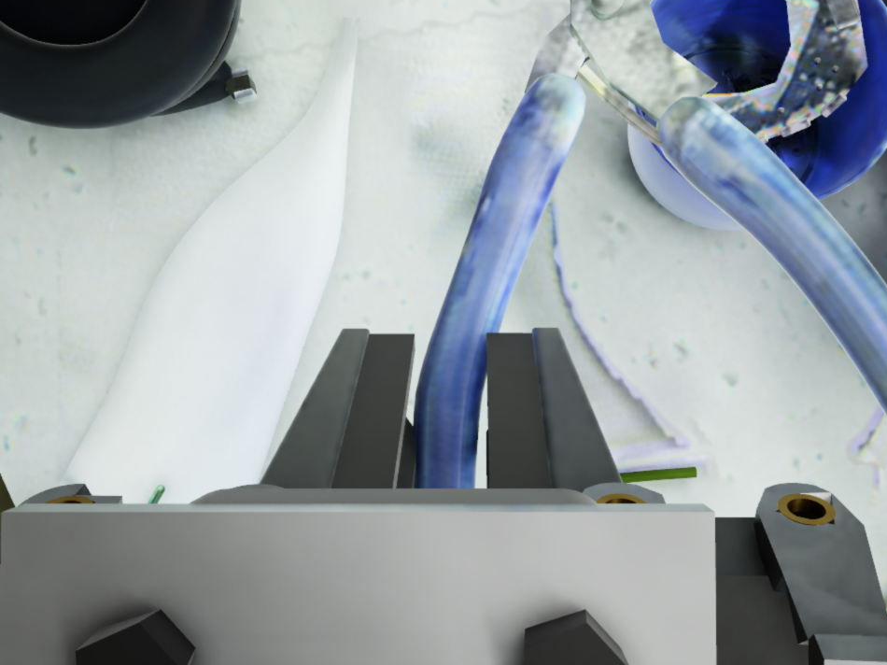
What forward advance puts the fingertips level with the white flat tapered slab at pixel <232, 299>? Reply in plain English.
Along the tool axis, the white flat tapered slab at pixel <232, 299> sits beyond the tool tip by 11.1 cm.

If you want to line up with the white flat tapered slab at pixel <232, 299>, is it a left or a right move? Reply in plain English.
To grasp the white flat tapered slab at pixel <232, 299>, the jaws have to slide left.

